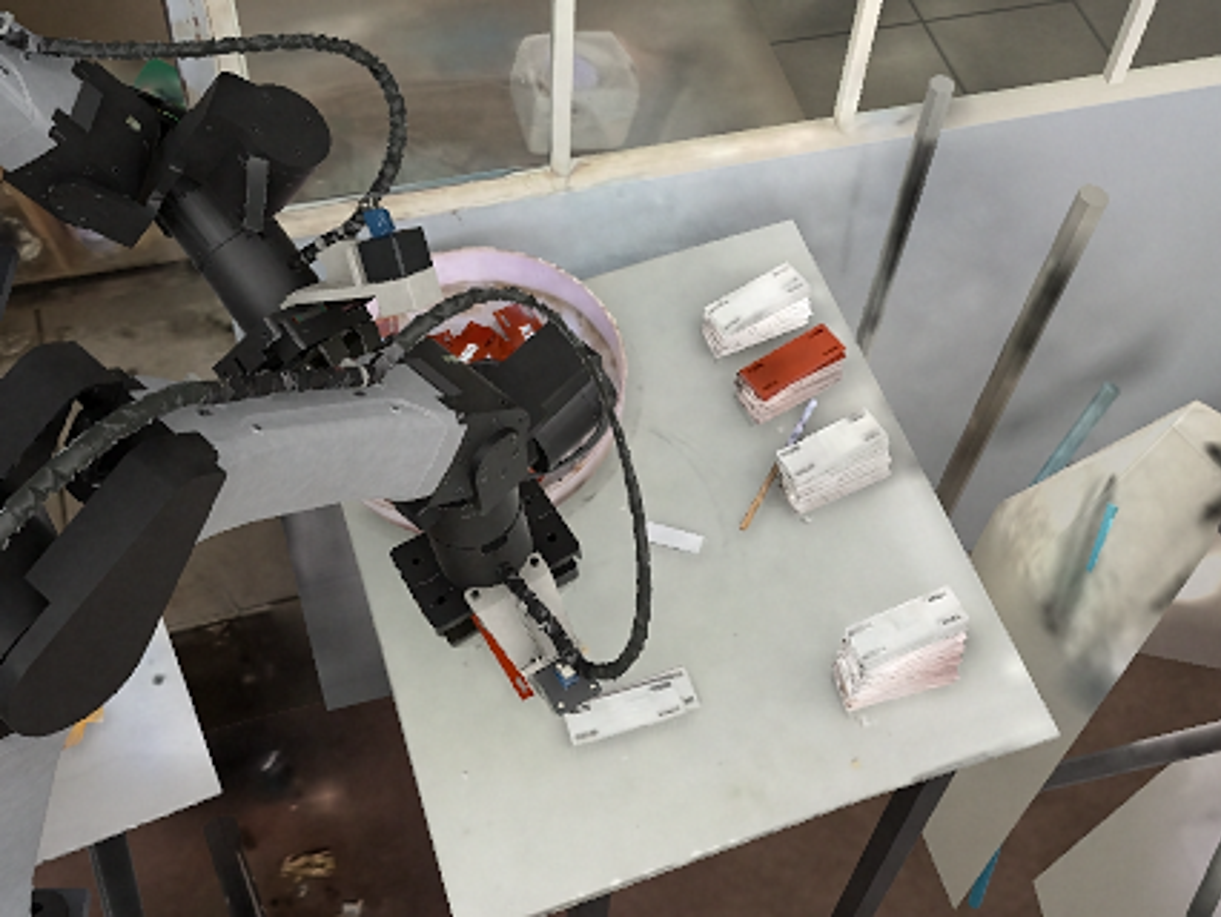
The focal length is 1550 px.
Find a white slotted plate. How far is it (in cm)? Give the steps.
Location: (643, 706)
Edges: (567, 728), (681, 695)
Apparent size = √((681 - 567)² + (728 - 695)²) = 119 px
Physical size ≈ 7.6 cm
Depth = focal length × physical size / apparent size = 1550 × 7.6 / 119 = 99.0 cm
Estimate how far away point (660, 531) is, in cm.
107.6
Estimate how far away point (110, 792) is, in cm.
97.4
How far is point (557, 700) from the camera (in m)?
0.895
